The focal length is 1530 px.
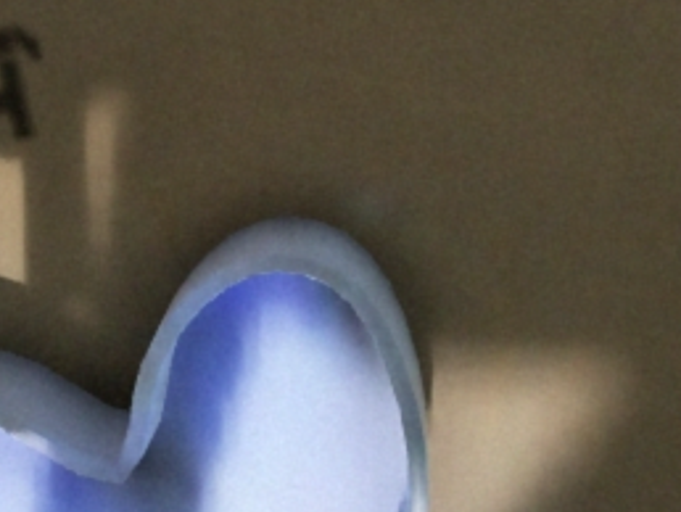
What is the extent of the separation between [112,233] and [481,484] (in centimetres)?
6.1

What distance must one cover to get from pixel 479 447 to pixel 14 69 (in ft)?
0.26

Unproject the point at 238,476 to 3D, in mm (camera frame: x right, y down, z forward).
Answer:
(-14, 30, 205)

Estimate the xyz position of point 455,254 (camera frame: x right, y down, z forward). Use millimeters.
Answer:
(15, 0, 200)

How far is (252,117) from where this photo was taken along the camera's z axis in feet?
0.64

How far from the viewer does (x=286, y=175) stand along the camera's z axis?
19.8cm

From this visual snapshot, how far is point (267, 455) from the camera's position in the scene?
20.4cm

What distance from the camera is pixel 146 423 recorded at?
18.9cm

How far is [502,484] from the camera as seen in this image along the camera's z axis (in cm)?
20.9

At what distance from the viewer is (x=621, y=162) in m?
0.20

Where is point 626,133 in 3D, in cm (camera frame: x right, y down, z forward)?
(3.6, -1.6, 19.5)

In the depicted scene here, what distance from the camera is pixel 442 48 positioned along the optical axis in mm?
193

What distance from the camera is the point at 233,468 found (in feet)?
0.67

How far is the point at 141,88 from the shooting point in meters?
0.20
